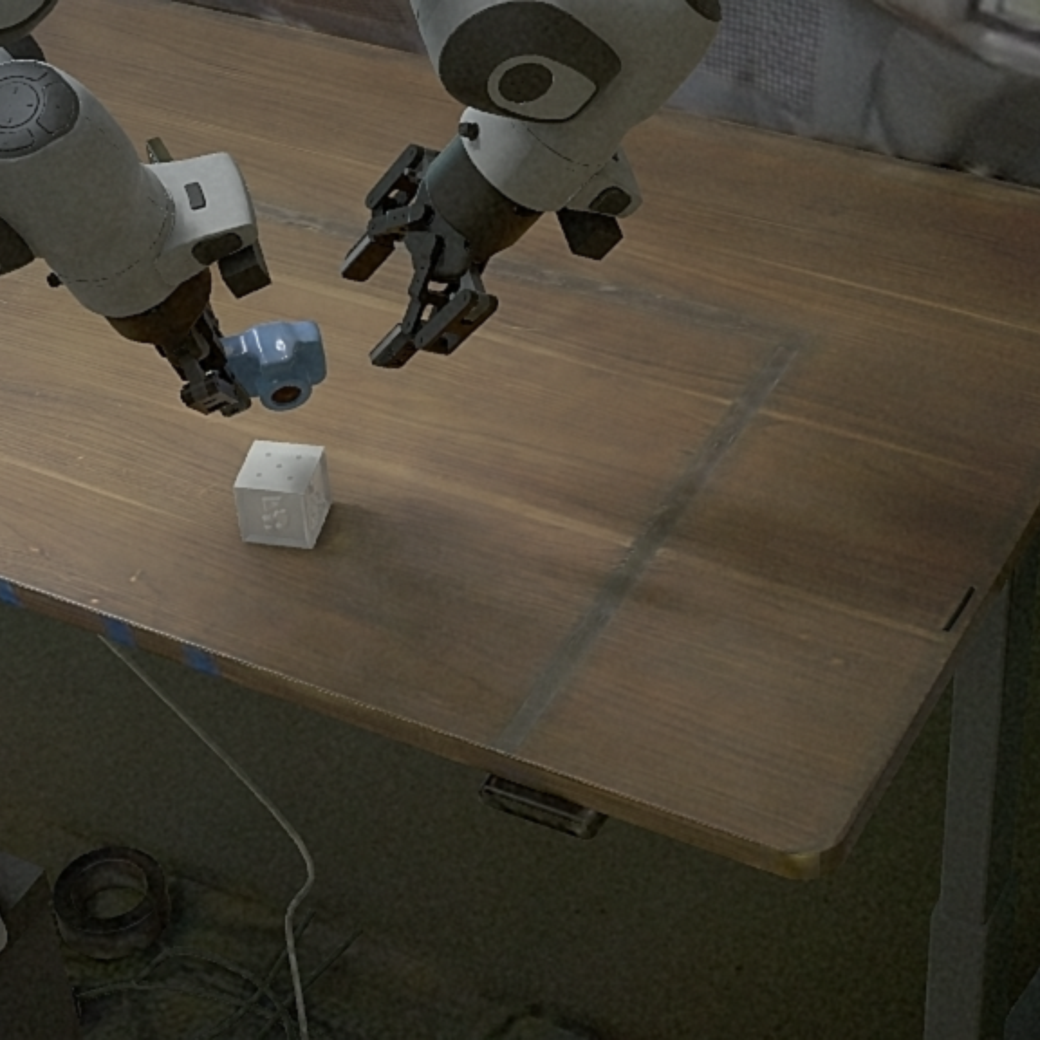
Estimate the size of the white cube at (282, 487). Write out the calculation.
Physical size ~ 7.4 cm
Opposite edges: (277, 545), (287, 442)
Size in the image = sqrt((287 - 277)**2 + (545 - 442)**2) = 103 px
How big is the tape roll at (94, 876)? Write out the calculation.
Physical size ~ 11.9 cm
Opposite edges: (56, 916), (167, 888)
Size in the image = sqrt((167 - 56)**2 + (916 - 888)**2) = 114 px
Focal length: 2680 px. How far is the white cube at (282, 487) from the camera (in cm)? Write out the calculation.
Depth = focal length * physical size / size in the image = 2680 * 7.4 / 103 = 192.5 cm
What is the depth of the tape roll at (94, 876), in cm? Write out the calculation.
Depth = focal length * physical size / size in the image = 2680 * 11.9 / 114 = 279.8 cm
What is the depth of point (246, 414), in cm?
204.1
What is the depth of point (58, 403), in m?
2.075
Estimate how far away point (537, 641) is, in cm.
181.8
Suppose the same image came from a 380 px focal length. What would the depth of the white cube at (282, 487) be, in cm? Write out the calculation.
Depth = focal length * physical size / size in the image = 380 * 7.4 / 103 = 27.3 cm
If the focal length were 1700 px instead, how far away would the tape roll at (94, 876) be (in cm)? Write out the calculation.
Depth = focal length * physical size / size in the image = 1700 * 11.9 / 114 = 177.5 cm
